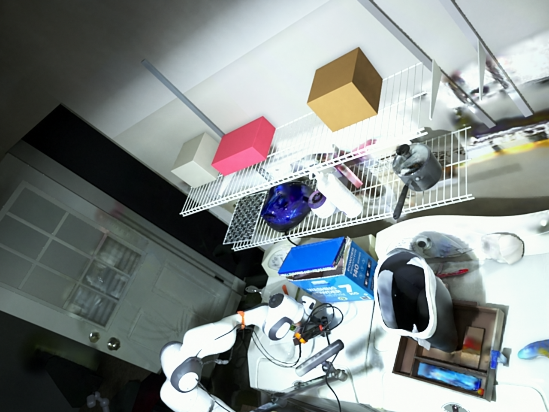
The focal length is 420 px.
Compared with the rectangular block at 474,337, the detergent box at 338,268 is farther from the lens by 0.54m.
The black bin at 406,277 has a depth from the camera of 1.55m.
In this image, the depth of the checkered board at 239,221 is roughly 2.16m.
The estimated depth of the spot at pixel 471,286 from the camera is 1.56m.
